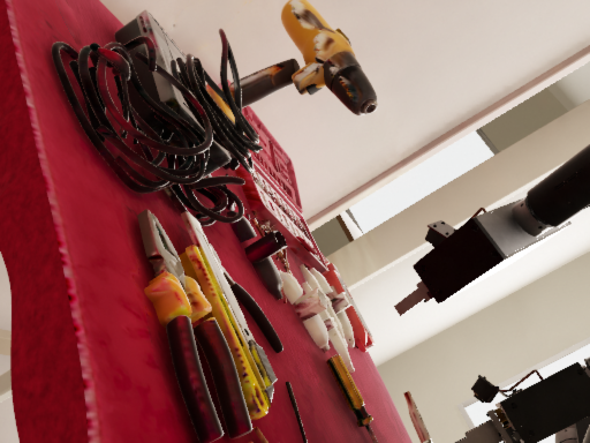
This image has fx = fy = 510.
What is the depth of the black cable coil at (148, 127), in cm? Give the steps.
Actual span: about 12.1 cm
Opposite edges: (87, 46), (190, 183)
Span in the image = sqrt((190 - 87)^2 + (183 - 46)^2) = 171 px
Distance = focal length * actual span / span in the image = 510 * 12.1 / 171 = 36.1 cm
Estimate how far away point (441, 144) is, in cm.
124.0
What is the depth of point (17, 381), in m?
0.228
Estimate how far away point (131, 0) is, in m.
0.653
